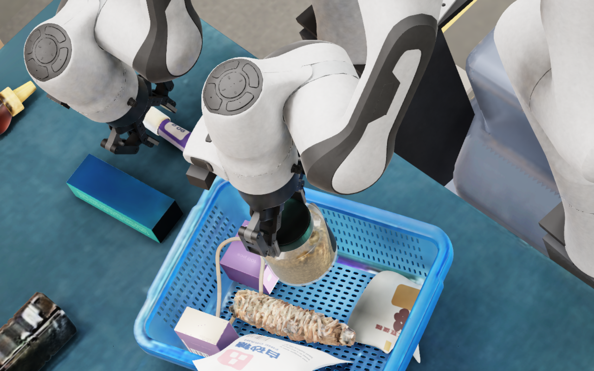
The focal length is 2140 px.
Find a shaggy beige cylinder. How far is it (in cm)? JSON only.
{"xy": [256, 310], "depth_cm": 271.6}
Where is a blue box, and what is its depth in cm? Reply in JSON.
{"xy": [104, 188], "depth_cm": 289.2}
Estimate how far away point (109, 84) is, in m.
2.691
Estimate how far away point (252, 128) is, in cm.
234.7
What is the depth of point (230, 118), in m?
2.330
